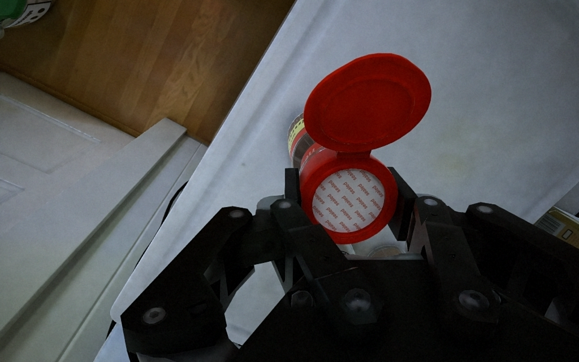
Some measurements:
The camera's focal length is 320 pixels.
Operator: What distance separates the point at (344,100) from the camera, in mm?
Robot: Depth: 106mm.
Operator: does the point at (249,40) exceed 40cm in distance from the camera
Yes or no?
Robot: yes
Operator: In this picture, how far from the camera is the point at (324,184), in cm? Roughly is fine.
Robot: The point at (324,184) sits about 14cm away.
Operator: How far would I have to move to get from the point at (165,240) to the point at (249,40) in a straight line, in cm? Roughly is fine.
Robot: I'd say 98cm.
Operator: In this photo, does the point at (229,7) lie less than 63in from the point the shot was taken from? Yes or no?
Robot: yes
